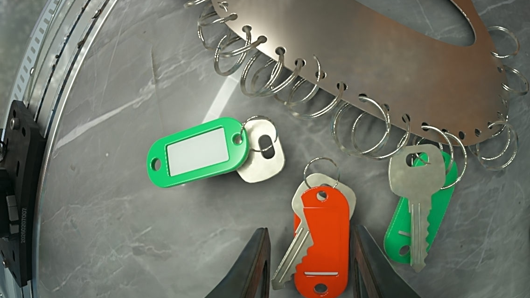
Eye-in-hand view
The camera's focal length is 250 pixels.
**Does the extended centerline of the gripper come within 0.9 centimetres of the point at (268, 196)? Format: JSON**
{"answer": false}

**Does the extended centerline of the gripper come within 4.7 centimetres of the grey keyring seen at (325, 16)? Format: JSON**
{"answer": false}

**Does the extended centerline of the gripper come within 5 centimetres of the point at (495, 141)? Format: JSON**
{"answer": false}

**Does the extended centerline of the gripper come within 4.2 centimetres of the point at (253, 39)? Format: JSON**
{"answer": false}

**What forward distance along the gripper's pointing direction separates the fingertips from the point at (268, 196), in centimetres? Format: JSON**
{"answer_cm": 2.1}

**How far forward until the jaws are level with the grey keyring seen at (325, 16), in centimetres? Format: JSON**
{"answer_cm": 4.8}

